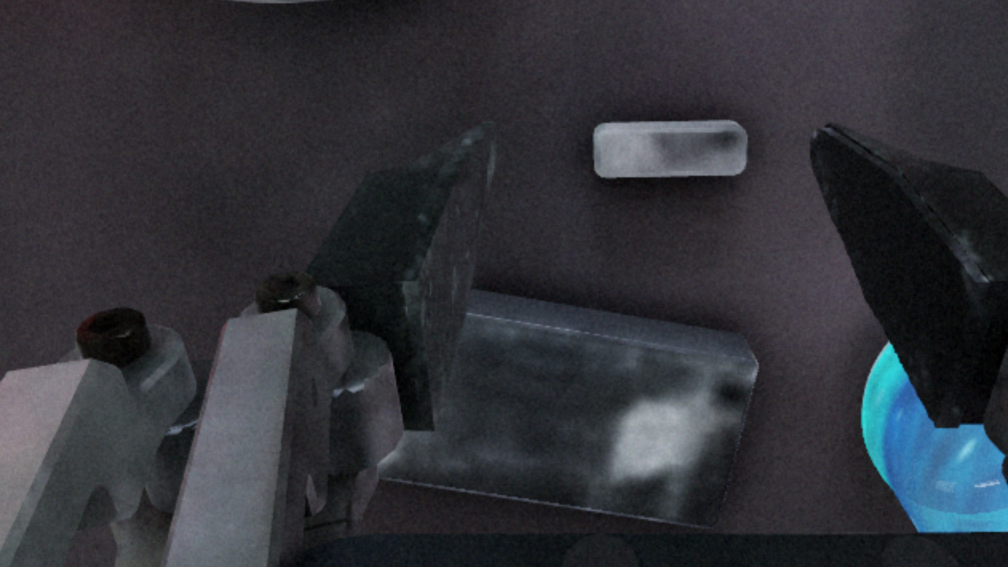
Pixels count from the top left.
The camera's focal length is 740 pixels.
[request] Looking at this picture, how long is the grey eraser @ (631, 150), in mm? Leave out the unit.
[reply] 39
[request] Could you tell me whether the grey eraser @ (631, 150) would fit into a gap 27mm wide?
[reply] Yes
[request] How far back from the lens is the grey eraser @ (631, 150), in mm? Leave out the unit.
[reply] 191
